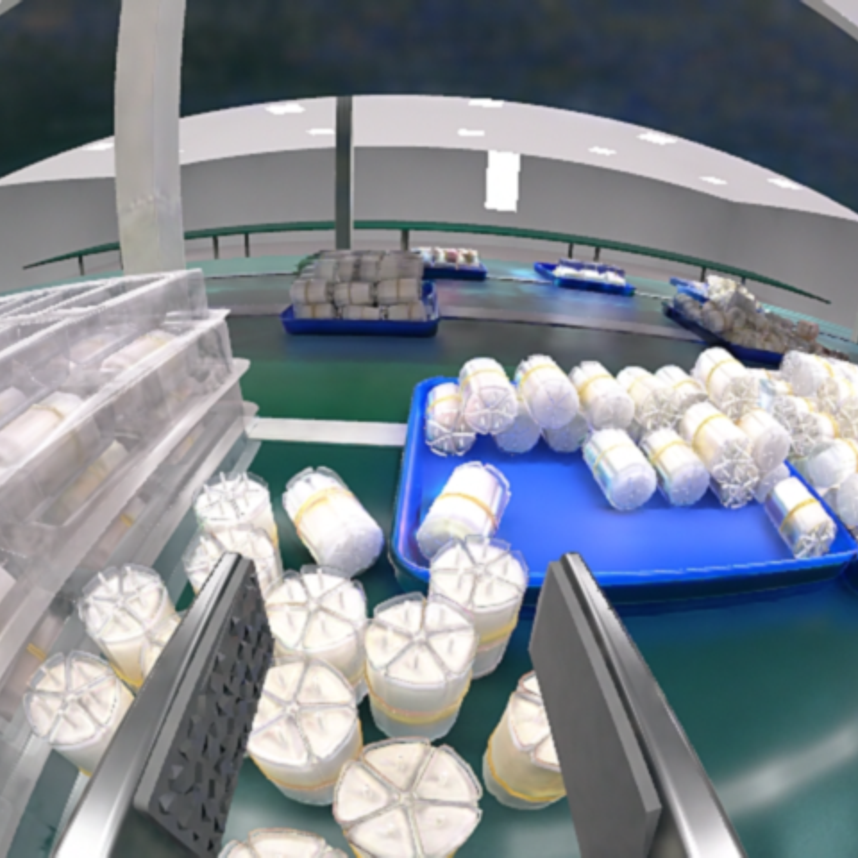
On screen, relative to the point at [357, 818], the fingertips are higher.
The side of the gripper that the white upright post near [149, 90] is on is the left.
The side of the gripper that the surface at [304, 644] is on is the left.
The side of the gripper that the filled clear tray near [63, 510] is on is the left.
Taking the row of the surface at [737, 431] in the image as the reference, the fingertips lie below it.
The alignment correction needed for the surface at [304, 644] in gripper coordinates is 34 mm to the left and 57 mm down.
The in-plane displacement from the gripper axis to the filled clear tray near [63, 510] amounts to 135 mm to the left and 19 mm down.
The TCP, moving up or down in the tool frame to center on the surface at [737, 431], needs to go 31 mm down.
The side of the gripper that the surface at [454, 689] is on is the right.
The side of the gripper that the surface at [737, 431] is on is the right.
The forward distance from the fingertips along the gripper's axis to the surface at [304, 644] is 40 mm.
